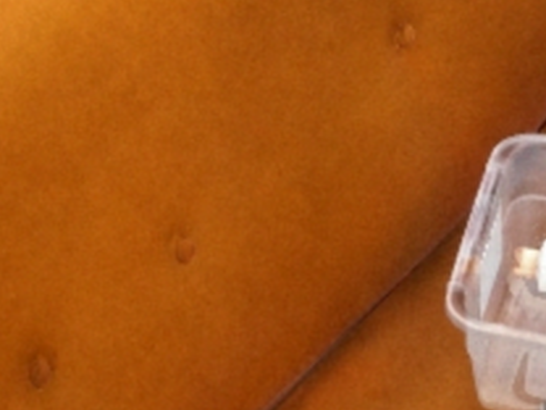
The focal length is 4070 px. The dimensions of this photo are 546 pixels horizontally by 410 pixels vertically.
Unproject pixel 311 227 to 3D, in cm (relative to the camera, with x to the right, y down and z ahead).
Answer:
(3.4, 2.0, 362.0)

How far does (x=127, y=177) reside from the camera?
345.5 centimetres

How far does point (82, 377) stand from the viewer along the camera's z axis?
3.420 meters

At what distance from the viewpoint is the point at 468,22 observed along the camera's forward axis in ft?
12.351

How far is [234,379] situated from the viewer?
358.6 centimetres

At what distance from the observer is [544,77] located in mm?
3878

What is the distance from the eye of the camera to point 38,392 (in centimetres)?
338.7

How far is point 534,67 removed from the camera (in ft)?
12.644

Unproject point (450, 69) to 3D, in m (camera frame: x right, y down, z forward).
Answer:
(0.163, -0.125, 3.748)

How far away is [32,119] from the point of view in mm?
3388

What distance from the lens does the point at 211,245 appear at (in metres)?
3.526

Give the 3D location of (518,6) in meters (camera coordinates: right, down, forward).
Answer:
(0.230, -0.186, 3.816)
